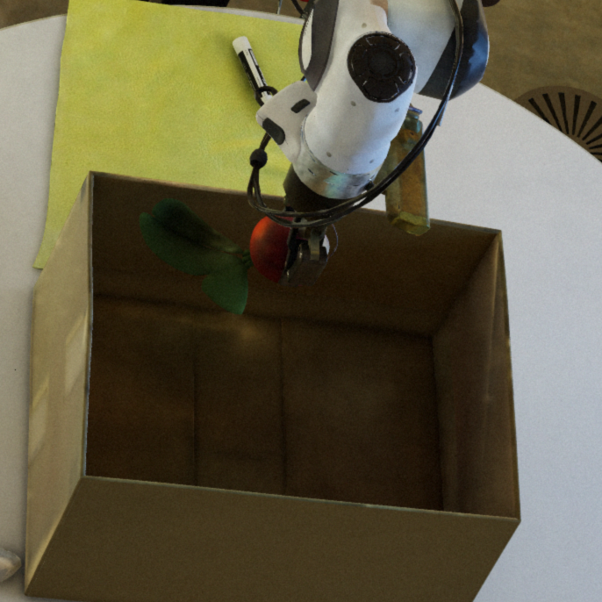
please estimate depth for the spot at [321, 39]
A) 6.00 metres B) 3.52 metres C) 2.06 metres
B
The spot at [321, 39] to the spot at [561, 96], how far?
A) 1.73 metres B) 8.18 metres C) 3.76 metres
A
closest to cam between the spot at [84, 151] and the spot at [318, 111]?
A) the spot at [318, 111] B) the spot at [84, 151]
A
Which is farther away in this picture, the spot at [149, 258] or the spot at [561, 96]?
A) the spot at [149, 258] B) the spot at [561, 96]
B
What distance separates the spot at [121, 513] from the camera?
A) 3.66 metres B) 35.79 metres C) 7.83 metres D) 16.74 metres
A
